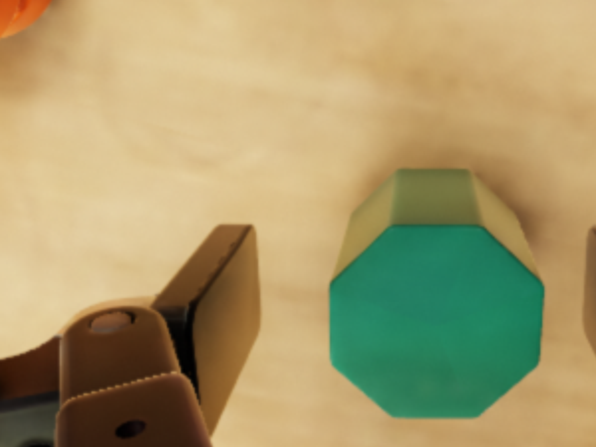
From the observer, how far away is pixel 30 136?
166 millimetres

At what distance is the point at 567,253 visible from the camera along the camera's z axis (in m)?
0.15

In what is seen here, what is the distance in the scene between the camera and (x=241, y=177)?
161mm

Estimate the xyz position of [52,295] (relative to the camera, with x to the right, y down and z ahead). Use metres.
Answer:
(-0.056, 0.016, 0.178)

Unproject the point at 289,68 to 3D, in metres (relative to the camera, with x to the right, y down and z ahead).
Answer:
(-0.002, -0.033, 0.151)

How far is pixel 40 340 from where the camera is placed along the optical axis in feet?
0.60

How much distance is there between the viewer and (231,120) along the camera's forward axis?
15.7 cm

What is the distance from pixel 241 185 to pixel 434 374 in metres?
0.06

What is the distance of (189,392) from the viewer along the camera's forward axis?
0.07 metres

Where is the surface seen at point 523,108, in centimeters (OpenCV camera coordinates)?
(4.9, -2.5, 14.5)

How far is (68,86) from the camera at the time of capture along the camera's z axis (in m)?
0.16

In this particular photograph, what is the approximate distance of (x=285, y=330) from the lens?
0.17m

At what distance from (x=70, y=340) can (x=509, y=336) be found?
0.07 metres

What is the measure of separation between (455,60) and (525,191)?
1.31 inches

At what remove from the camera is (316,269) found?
0.542ft

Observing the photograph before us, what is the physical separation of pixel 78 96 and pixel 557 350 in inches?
4.84
